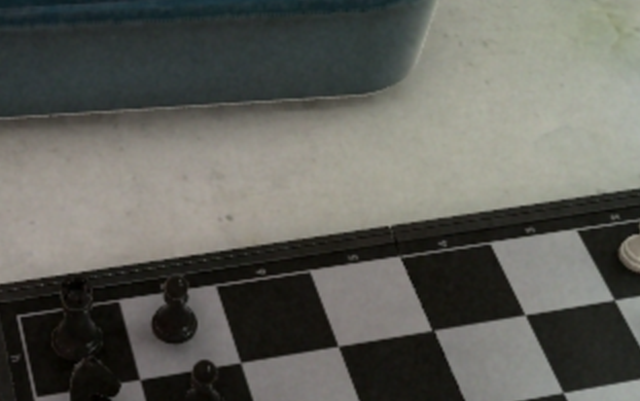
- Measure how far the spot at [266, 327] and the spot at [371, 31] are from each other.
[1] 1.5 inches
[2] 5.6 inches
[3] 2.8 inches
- [2]
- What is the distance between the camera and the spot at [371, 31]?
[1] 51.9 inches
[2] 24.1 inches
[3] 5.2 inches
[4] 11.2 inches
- [2]
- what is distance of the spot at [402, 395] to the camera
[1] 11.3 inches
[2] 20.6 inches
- [2]
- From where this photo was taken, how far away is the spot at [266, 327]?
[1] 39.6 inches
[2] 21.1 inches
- [2]
